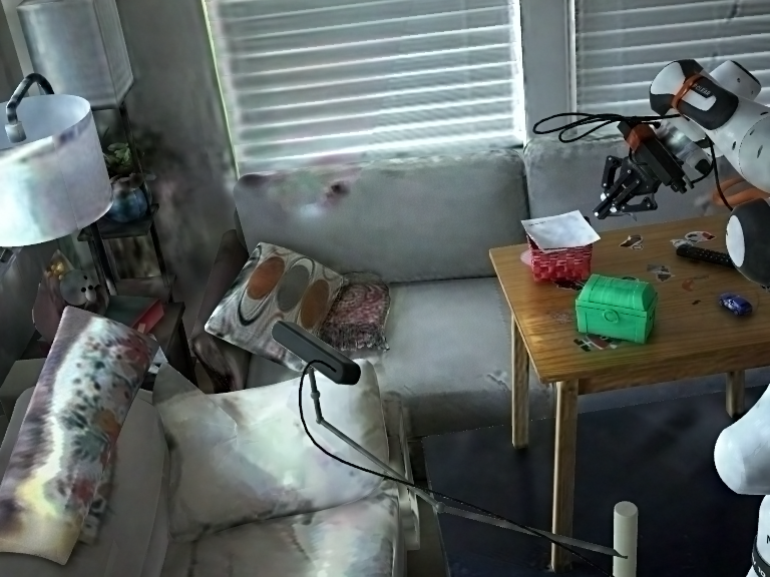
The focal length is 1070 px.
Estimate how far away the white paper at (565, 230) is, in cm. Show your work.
Real span ≈ 12.5 cm
Edges: (531, 237), (591, 226)
Apparent span = √((591 − 531)² + (237 − 226)²) = 61 px
Depth = focal length × real span / apparent span = 1070 × 12.5 / 61 = 219.3 cm
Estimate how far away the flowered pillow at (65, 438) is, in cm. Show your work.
Real span ≈ 20.4 cm
Edges: (22, 422), (110, 455)
Apparent span = √((110 − 22)² + (455 − 422)²) = 94 px
Depth = focal length × real span / apparent span = 1070 × 20.4 / 94 = 232.2 cm
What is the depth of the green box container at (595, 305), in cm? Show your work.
Real span ≈ 15.1 cm
Edges: (575, 302), (655, 314)
Apparent span = √((655 − 575)² + (314 − 302)²) = 81 px
Depth = focal length × real span / apparent span = 1070 × 15.1 / 81 = 199.5 cm
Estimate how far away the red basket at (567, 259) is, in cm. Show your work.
Real span ≈ 12.3 cm
Edges: (530, 256), (590, 262)
Apparent span = √((590 − 530)² + (262 − 256)²) = 60 px
Depth = focal length × real span / apparent span = 1070 × 12.3 / 60 = 219.3 cm
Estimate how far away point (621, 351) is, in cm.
199.0
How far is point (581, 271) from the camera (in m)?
2.20
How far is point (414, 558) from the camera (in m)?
2.88
